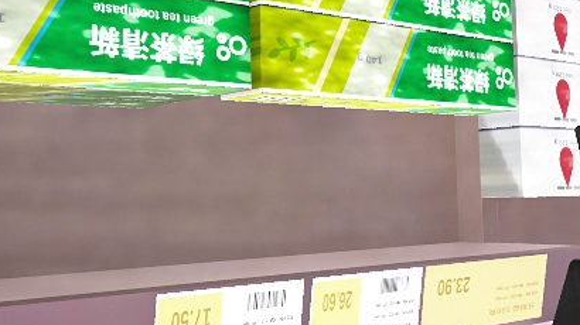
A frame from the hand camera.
The range from the camera to the toothpaste box at column 542, row 150 is six hundred eighteen millimetres.
The green toothpaste box at column 418, row 61 is roughly fifty-six millimetres across.
